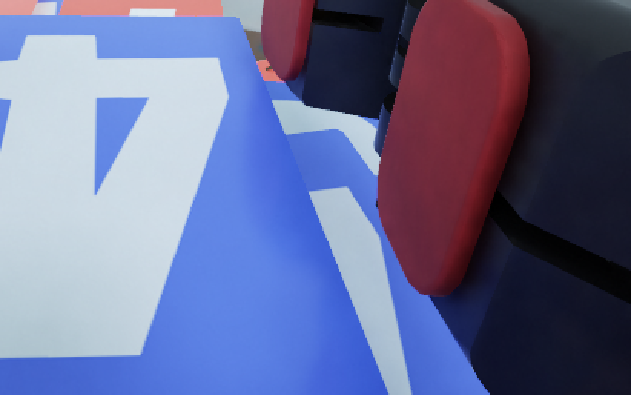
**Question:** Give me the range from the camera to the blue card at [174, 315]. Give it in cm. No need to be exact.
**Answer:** About 9 centimeters from the camera.

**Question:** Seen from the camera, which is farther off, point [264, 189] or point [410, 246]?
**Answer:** Point [264, 189] is more distant.

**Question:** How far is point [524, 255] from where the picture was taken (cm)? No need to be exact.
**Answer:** 7 centimeters.

